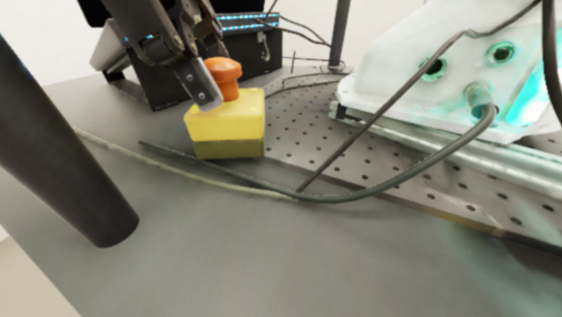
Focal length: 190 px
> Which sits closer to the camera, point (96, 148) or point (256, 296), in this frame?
Point (256, 296)
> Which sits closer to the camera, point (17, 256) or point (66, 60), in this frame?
Point (17, 256)
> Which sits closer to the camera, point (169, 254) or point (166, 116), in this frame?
Point (169, 254)
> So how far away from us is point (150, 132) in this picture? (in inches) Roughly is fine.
About 10 inches
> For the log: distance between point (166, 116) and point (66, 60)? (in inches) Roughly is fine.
About 57 inches
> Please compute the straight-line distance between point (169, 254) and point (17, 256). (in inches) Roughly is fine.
About 62 inches
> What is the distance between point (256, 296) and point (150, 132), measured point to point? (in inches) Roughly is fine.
About 10 inches
